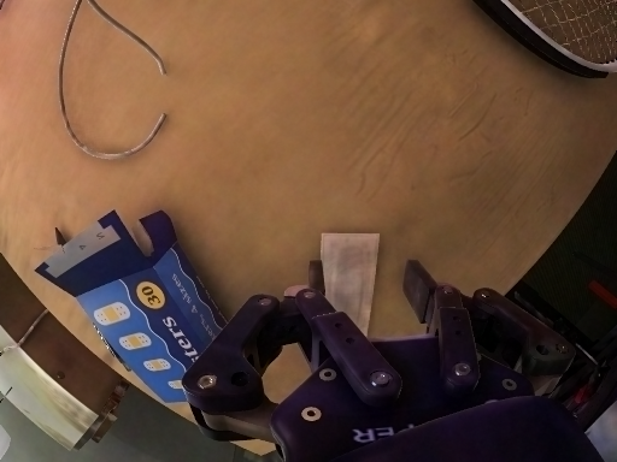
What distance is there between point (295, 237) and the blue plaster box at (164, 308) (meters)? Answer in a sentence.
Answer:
The direct distance between point (295, 237) and the blue plaster box at (164, 308) works out to 0.087 meters.
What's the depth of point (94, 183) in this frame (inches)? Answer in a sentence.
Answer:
The camera sees point (94, 183) at a depth of 6.2 inches.
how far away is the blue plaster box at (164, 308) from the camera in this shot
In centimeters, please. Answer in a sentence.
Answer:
The camera is separated from the blue plaster box at (164, 308) by 14.1 centimeters.
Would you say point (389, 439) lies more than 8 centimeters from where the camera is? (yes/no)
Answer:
No
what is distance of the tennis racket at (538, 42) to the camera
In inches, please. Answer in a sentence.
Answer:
The tennis racket at (538, 42) appears at a camera distance of 4.5 inches.
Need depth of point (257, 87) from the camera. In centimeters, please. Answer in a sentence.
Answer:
The camera sees point (257, 87) at a depth of 14.4 centimeters.
